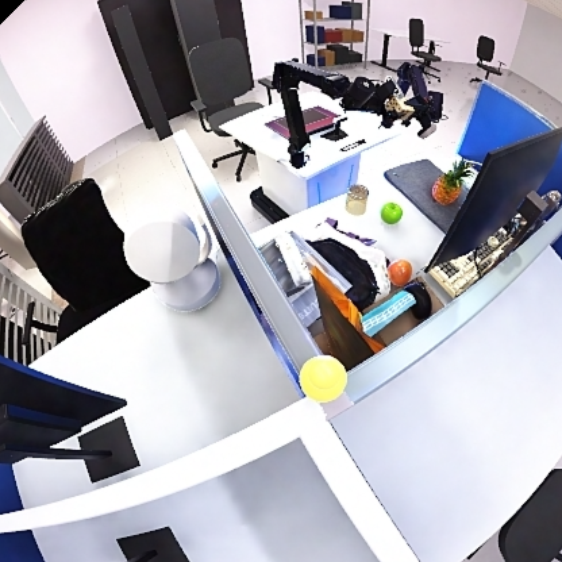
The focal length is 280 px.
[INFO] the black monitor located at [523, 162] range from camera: 0.38 metres.
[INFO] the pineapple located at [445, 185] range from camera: 0.85 metres.
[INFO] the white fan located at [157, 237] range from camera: 0.61 metres.
